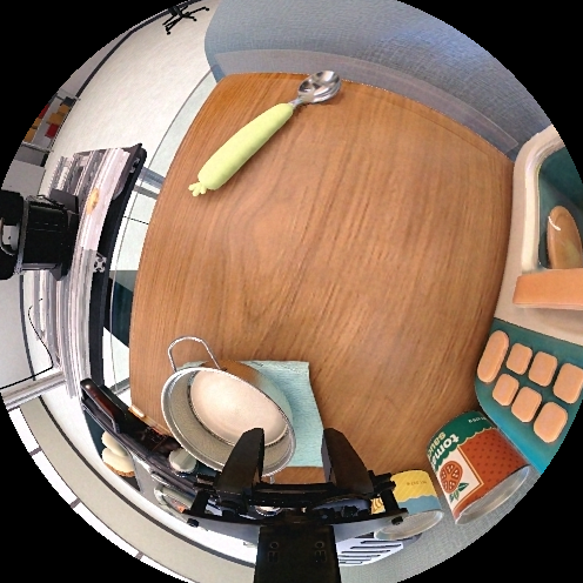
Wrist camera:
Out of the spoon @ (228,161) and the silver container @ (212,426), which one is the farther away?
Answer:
silver container
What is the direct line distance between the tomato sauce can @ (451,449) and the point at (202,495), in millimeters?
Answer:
172
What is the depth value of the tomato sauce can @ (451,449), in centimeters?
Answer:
9.8
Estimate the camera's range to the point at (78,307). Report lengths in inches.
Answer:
7.1
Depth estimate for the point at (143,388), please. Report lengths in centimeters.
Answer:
17.1
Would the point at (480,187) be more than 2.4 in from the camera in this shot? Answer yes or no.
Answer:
Yes.
